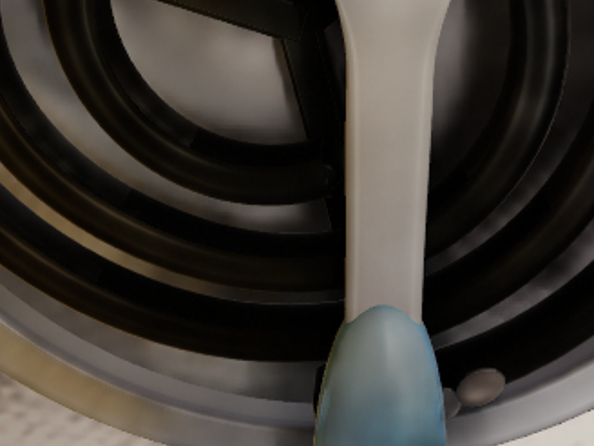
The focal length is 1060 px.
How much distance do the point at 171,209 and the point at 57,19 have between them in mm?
27

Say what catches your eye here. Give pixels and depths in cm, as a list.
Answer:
- ladle [370, 358]: 12.5 cm

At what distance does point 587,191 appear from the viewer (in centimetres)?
11.9

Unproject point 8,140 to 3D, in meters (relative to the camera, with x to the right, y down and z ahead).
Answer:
(-0.032, -0.009, 0.122)

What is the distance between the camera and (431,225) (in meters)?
0.12

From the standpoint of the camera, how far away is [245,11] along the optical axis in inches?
4.72

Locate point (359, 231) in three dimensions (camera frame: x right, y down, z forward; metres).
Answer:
(0.007, 0.001, 0.119)

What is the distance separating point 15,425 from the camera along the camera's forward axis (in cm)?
16.9

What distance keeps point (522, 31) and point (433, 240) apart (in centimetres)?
2.7

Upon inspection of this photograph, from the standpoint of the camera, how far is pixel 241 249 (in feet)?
0.42

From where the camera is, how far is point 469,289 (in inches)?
5.03

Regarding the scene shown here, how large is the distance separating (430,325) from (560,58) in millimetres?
37

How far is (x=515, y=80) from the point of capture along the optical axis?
0.12m

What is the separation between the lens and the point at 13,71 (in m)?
0.12

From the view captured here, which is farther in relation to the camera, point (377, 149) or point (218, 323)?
point (218, 323)
